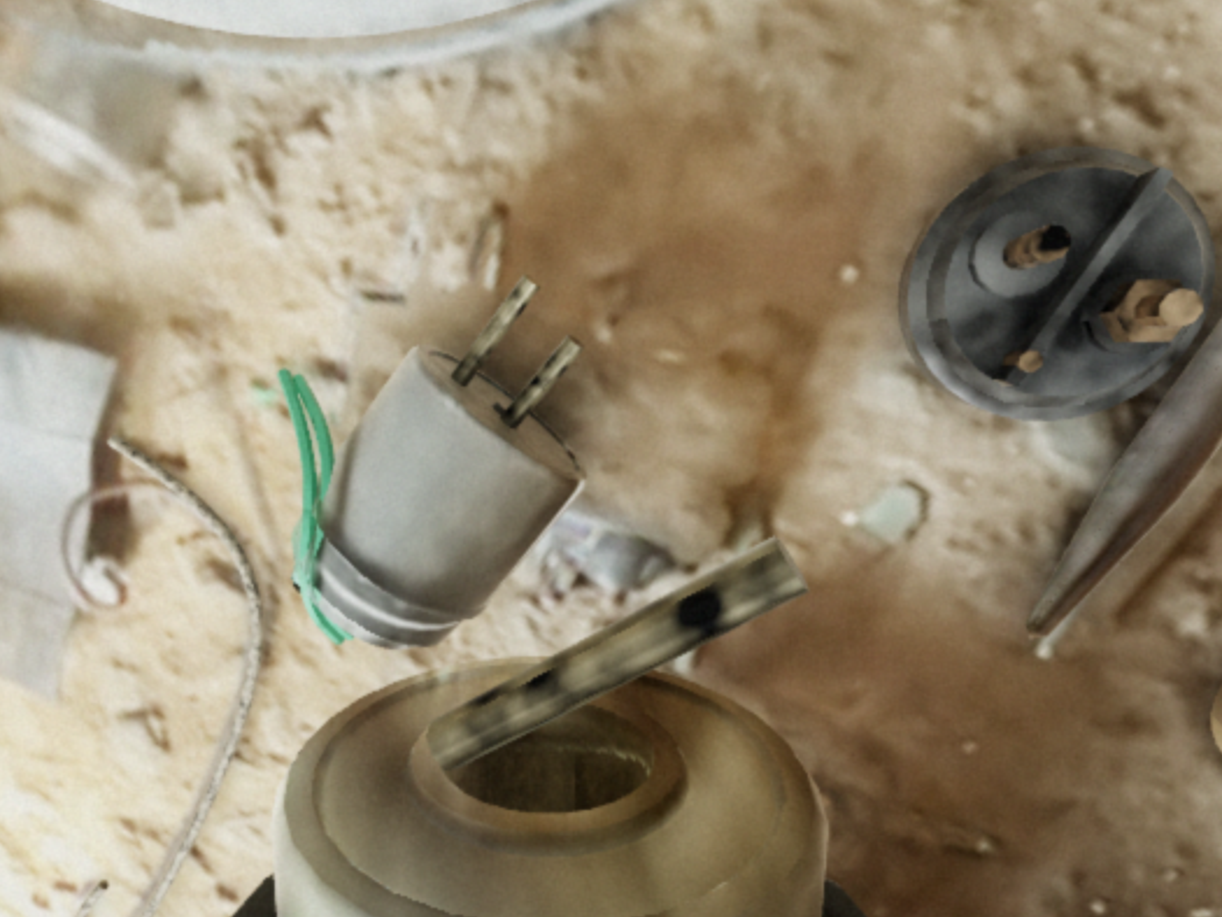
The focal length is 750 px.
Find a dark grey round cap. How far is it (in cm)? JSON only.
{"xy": [1083, 282], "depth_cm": 16.7}
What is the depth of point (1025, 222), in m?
0.171
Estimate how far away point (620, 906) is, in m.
0.062
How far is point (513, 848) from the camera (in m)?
0.069
